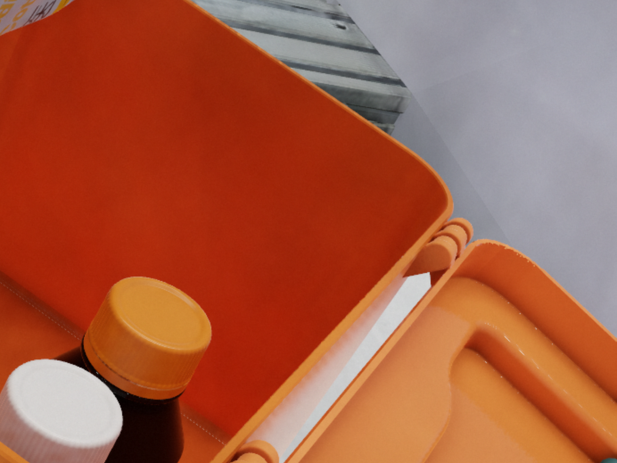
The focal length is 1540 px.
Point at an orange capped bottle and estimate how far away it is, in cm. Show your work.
Position in the image: (152, 344)
Opposite edges: (98, 311), (197, 364)
Size in pixels = √((197 - 98)² + (364 - 311)²) = 112 px
Real size ≈ 2.8 cm
Distance = focal length · real size / size in pixels = 1540 · 2.8 / 112 = 38.5 cm
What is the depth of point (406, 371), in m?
0.405
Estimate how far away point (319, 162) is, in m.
0.472
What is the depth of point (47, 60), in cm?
49.4
